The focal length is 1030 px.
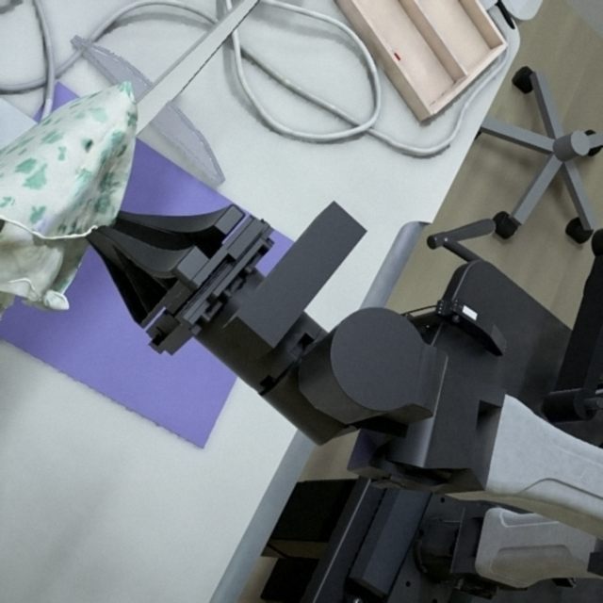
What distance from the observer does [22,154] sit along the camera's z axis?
601mm

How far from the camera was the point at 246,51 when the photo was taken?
3.838 ft

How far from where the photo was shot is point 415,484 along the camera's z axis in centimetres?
63.6

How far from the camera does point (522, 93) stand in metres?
2.409

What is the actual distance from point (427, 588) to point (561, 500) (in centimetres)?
48.8

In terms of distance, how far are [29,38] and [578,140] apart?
1.475 meters

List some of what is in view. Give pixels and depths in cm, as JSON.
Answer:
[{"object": "white cables", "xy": [385, 139], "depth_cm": 125.4}, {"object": "transparent screen", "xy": [170, 123], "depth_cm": 108.4}]

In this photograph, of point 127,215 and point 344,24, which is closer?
point 127,215

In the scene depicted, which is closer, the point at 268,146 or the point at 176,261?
the point at 176,261

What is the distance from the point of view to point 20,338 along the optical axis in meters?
0.995

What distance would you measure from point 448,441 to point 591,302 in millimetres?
563

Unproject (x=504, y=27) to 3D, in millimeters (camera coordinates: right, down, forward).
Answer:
(274, -370, 1398)

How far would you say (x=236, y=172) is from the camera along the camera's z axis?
3.770 ft

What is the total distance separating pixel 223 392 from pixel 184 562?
178mm

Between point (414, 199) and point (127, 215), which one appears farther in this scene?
point (414, 199)

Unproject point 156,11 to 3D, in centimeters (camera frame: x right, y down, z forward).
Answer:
(-15.8, -31.7, 113.2)

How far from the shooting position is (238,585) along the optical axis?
3.534ft

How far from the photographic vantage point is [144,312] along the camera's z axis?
658 mm
